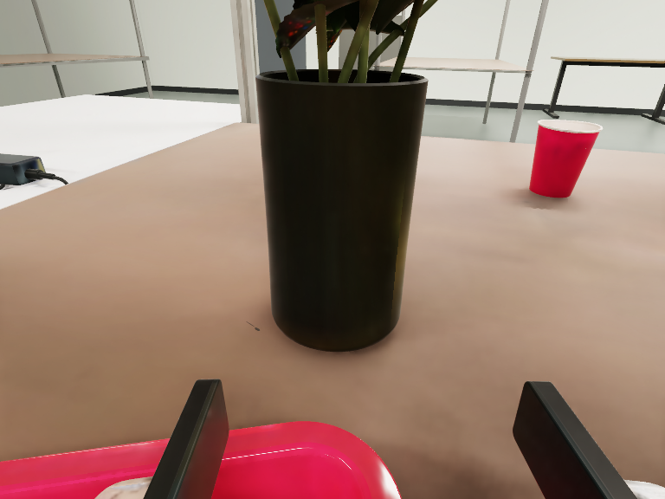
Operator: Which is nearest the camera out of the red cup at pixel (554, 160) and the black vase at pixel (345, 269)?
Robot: the black vase
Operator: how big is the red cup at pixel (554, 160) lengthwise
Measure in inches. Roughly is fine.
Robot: about 4 inches
